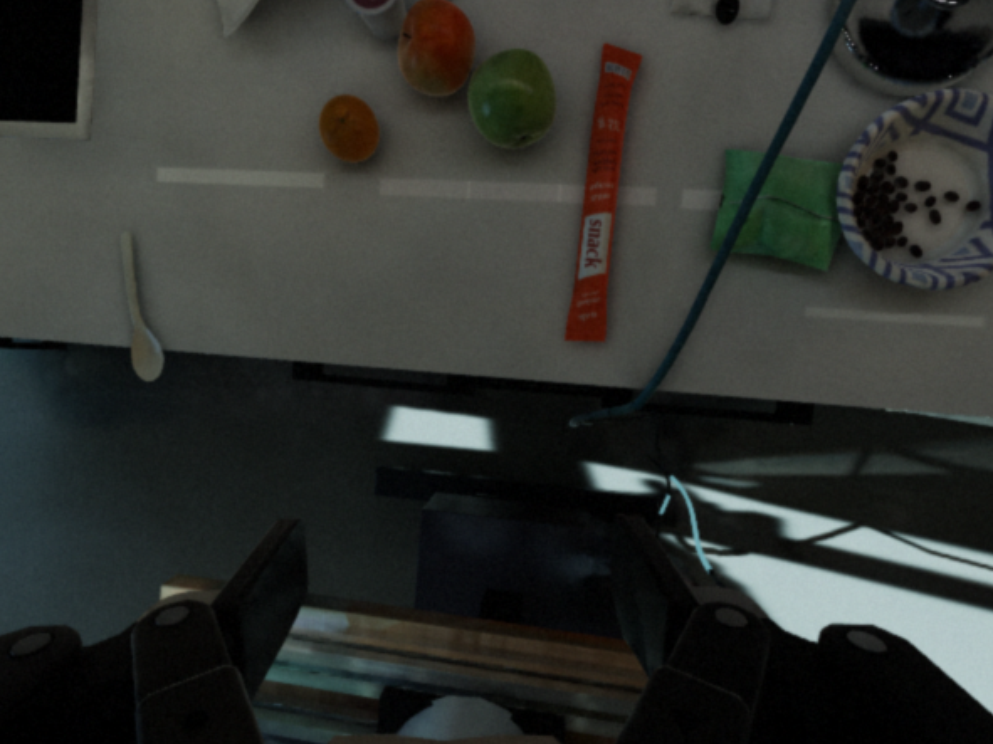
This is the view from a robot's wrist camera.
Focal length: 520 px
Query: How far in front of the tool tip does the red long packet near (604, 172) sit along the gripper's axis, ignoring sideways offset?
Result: 34.2 cm
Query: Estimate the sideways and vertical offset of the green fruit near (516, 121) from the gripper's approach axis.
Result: 3.4 cm right; 18.7 cm up
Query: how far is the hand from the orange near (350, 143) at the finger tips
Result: 40.7 cm
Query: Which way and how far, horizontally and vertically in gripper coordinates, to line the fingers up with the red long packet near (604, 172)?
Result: 11.2 cm right; 15.5 cm up
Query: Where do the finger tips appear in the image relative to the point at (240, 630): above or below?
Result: above
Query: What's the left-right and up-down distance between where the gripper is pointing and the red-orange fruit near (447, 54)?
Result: 2.0 cm left; 24.4 cm up
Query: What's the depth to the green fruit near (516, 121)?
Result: 41.0 cm
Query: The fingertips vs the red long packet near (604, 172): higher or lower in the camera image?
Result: lower
